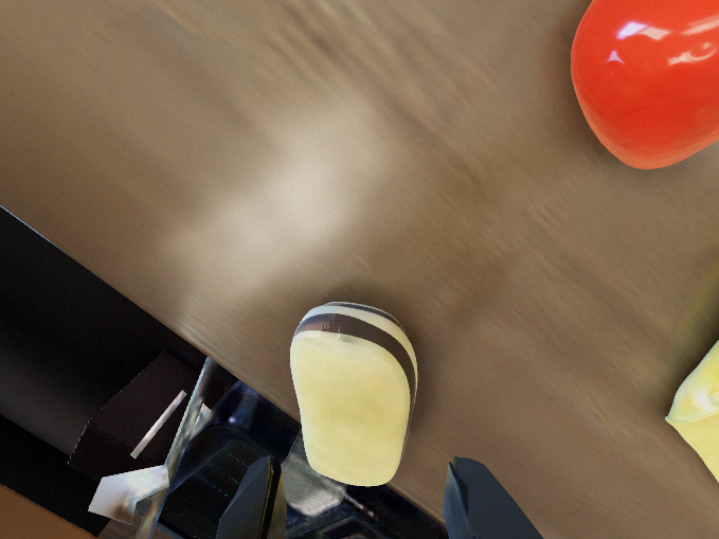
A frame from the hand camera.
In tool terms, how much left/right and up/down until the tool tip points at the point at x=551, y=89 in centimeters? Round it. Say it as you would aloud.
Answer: five centimetres right; twelve centimetres up
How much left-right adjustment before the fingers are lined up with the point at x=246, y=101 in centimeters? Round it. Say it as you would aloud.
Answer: four centimetres left
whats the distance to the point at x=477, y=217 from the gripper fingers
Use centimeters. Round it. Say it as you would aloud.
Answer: ten centimetres
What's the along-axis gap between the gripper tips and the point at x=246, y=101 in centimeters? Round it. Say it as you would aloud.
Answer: five centimetres
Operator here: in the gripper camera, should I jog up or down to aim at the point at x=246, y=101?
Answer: up
